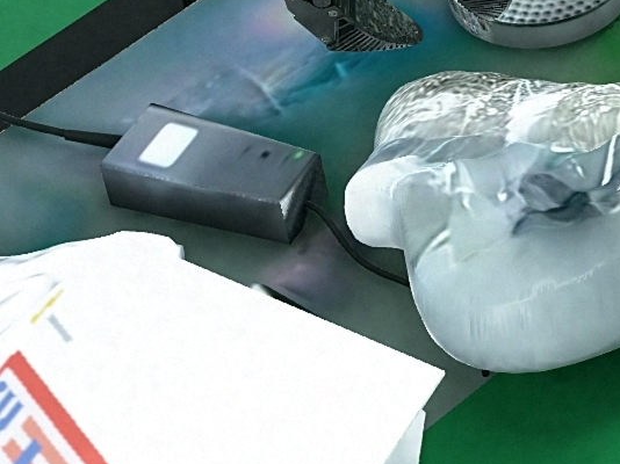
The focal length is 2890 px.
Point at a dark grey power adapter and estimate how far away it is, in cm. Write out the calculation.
Location: (258, 187)
Edges: (183, 221), (206, 119)
Size in the image = √((206 − 183)² + (221 − 119)²) = 105 px
Physical size ≈ 5.8 cm
Distance from the camera = focal length × physical size / size in the image = 2890 × 5.8 / 105 = 159.6 cm
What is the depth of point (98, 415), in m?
1.340
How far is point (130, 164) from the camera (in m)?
1.568
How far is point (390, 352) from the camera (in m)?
1.346
